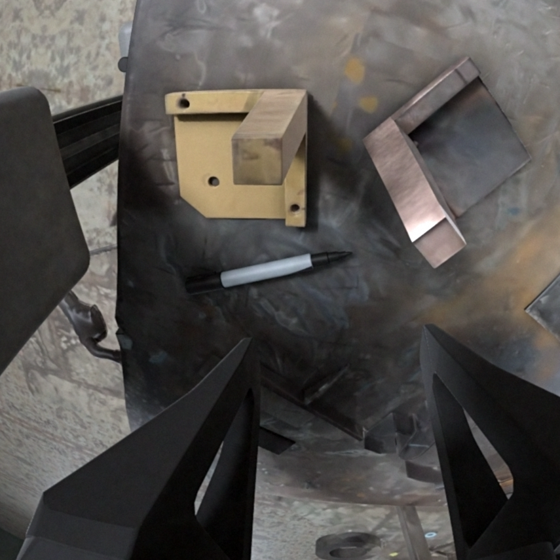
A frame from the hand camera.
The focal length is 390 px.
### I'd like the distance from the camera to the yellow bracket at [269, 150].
120 millimetres

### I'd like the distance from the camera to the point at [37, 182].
239 millimetres

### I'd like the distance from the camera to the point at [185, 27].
266 millimetres

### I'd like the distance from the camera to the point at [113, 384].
1789 millimetres

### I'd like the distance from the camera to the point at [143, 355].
465 millimetres

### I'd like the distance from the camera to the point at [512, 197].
312 millimetres

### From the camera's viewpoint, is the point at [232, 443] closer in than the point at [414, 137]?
yes

